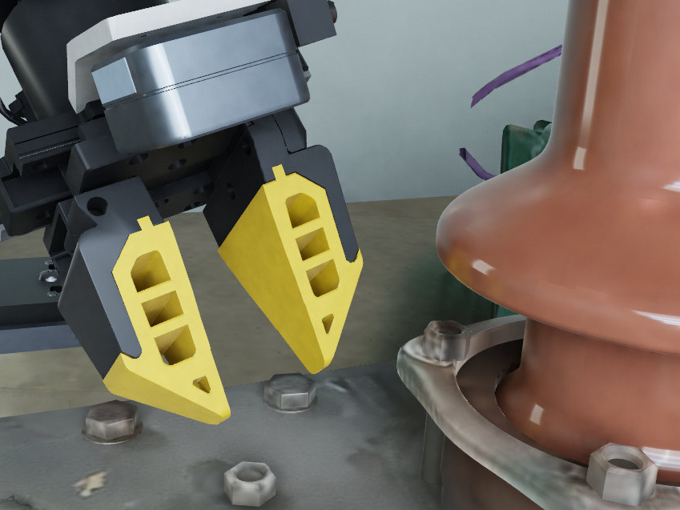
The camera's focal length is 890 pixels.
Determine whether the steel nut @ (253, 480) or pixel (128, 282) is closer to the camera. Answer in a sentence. Measured from the camera, the closer of the steel nut @ (253, 480) and pixel (128, 282) is pixel (128, 282).
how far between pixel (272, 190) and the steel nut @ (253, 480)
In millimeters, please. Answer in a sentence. In the real scene, pixel (272, 190) and the steel nut @ (253, 480) are separated by 103 mm, point to point.
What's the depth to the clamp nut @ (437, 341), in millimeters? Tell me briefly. The depth at the clamp nut @ (437, 341) is 292 mm.
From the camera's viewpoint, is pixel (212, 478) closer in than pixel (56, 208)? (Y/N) N
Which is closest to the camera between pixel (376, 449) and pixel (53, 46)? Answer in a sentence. Between pixel (376, 449) and pixel (53, 46), the lens is nearest to pixel (53, 46).
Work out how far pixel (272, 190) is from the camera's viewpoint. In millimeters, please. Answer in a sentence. From the viewpoint of this photo, pixel (272, 190) is 273 mm away.
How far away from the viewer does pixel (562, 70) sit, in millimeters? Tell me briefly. The depth of pixel (562, 70) is 253 mm.
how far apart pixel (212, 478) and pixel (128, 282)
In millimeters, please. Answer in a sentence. The vector from pixel (212, 478) to pixel (128, 282) has a length of 94 mm.
